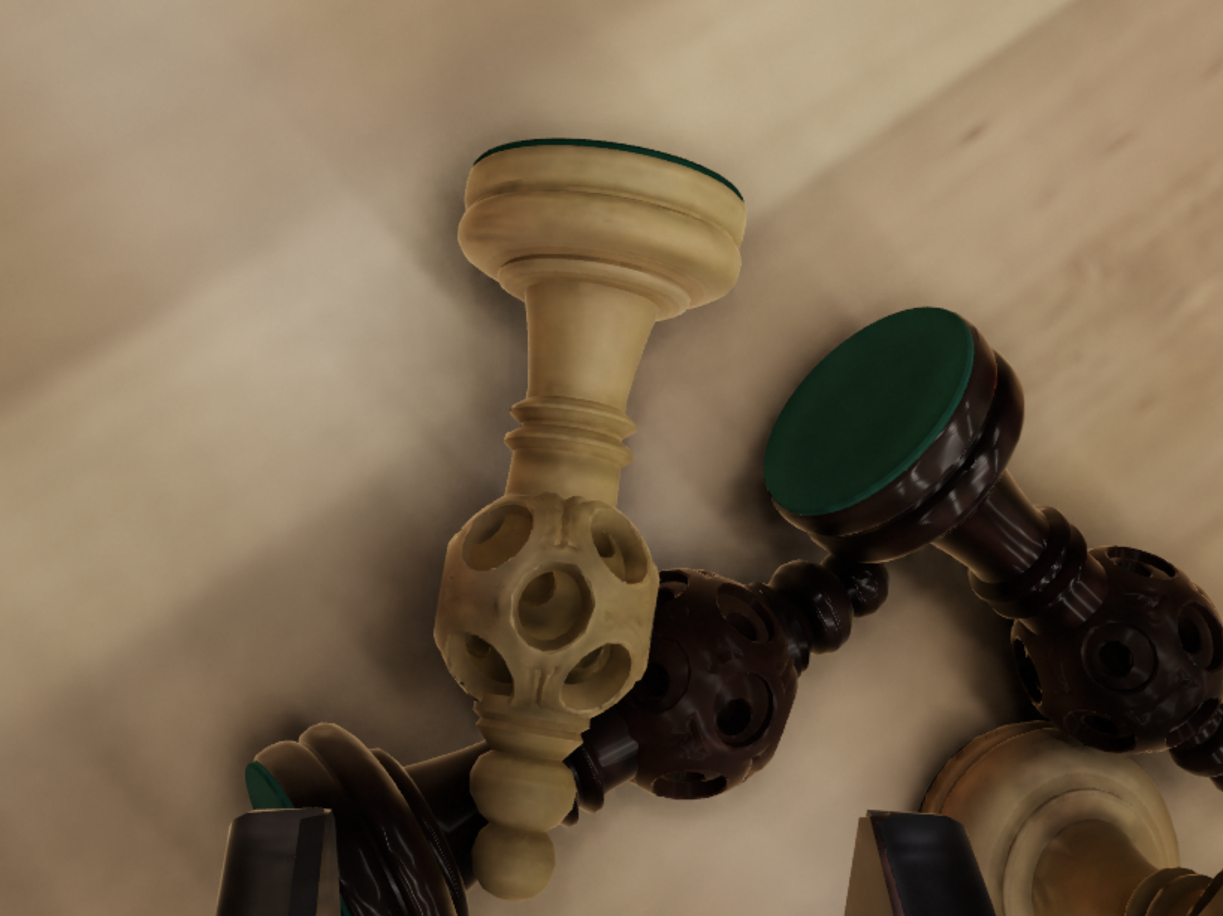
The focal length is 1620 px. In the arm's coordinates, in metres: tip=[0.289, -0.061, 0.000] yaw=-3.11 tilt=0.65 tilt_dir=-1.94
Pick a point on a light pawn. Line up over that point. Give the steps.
Light pawn: at (562, 589)
Going straight down, the gripper lands at: (512, 796)
Gap right in the picture ≈ 0.005 m
Gap up in the picture ≈ 0.018 m
Picture right, in the arm's axes = (cos(yaw), sin(yaw)) = (cos(-3.11), sin(-3.11)) = (-1.000, -0.032)
Picture up, in the arm's axes = (-sin(yaw), cos(yaw)) = (0.032, -1.000)
Move = gap right · picture right + gap up · picture up = 0.005 · (-1.000, -0.032) + 0.018 · (0.032, -1.000) = (-0.004, -0.018) m
New position = tip + move = (0.289, -0.061) + (-0.004, -0.018) = (0.285, -0.079) m
Distance to move = √((-0.004)² + (-0.018)²) = 0.018 m
Lined up already (within 0.02 m)? 0.018 < 0.02, so yes
